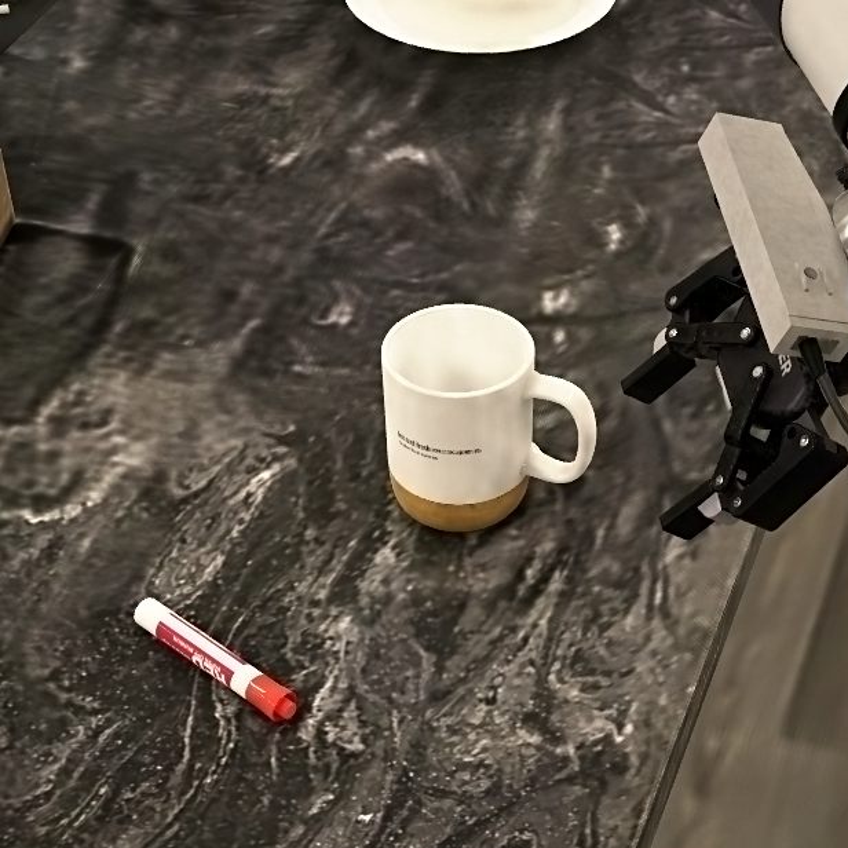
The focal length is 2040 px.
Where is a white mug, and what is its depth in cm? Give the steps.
Location: (467, 428)
Edge pixels: (483, 305), (496, 521)
Size in the image = sqrt((496 - 483)^2 + (521 - 305)^2) = 216 px
Actual size: about 12.9 cm
Distance = focal length * actual size / size in the image = 2040 * 12.9 / 216 = 121.8 cm
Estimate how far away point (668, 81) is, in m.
1.624
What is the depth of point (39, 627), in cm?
117.8
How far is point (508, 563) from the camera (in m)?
1.218
